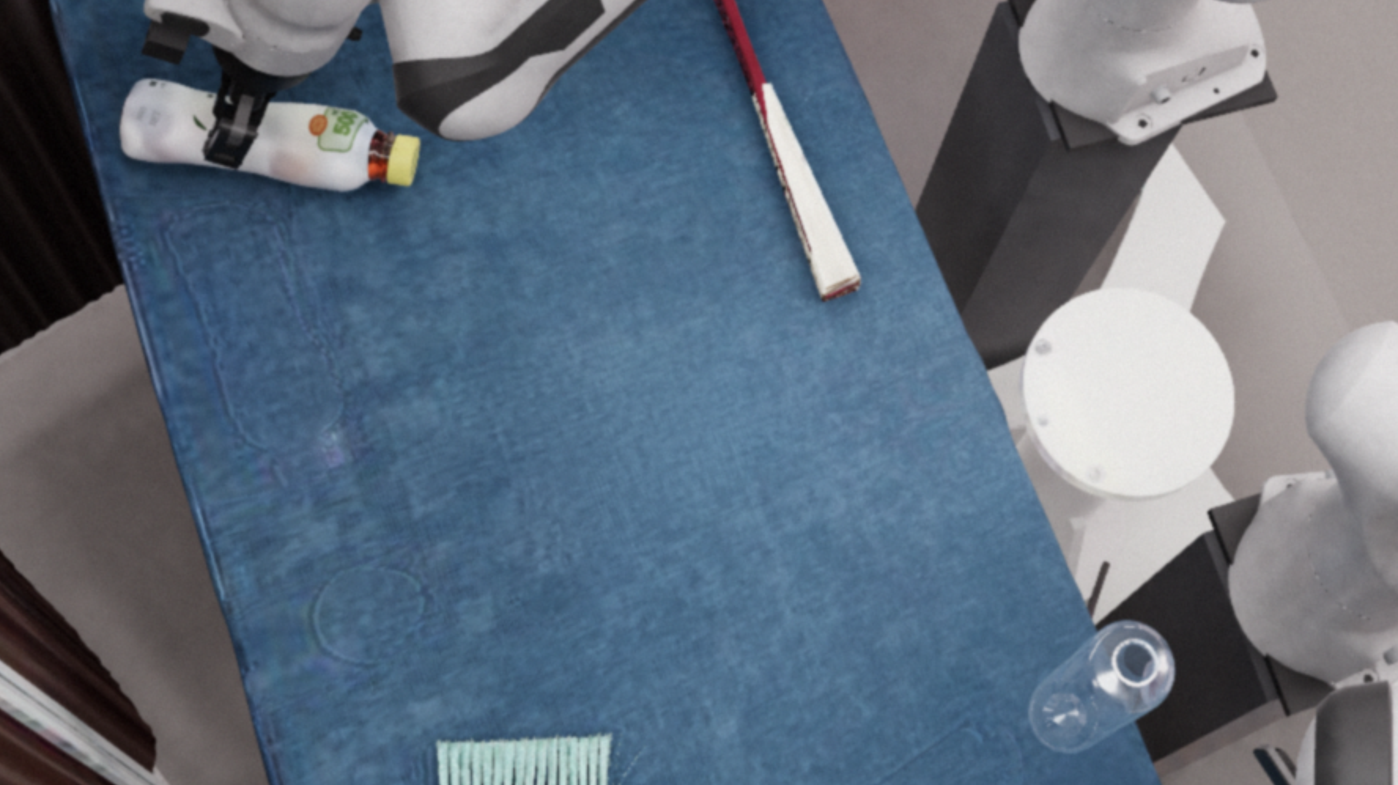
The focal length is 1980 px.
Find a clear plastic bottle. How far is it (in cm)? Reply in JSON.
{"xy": [1115, 664], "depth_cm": 132.2}
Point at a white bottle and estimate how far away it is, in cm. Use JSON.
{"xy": [309, 136], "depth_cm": 153.1}
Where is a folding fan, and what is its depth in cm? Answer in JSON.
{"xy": [816, 222], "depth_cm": 161.1}
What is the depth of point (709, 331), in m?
1.591
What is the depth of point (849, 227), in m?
1.649
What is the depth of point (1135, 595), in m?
1.790
